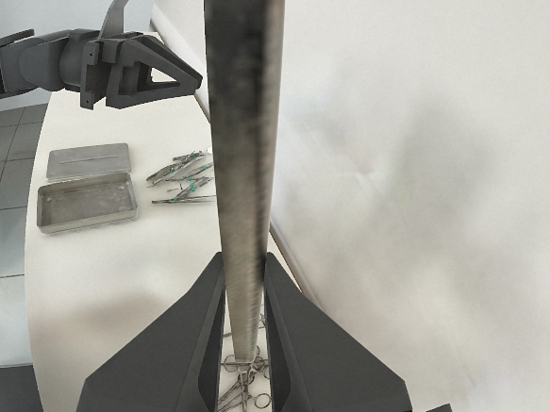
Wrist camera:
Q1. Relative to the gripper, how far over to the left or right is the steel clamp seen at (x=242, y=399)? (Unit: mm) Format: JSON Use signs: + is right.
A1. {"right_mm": -6}

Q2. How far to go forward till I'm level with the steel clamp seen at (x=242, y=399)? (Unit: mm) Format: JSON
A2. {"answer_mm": 44}

